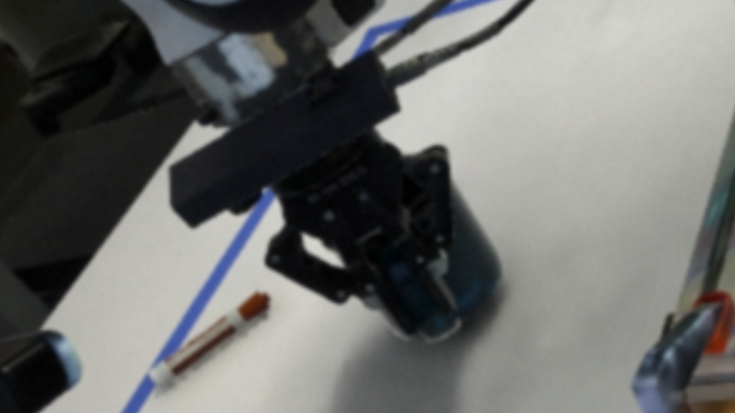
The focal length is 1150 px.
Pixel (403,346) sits 83.8 centimeters from the camera.
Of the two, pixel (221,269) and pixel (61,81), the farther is pixel (61,81).
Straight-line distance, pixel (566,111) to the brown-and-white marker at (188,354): 37.7 centimeters.
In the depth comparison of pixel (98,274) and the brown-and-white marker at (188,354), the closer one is the brown-and-white marker at (188,354).
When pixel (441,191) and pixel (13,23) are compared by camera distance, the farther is pixel (13,23).
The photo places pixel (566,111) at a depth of 96.0 centimeters.
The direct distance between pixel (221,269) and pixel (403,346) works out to 30.8 centimeters.
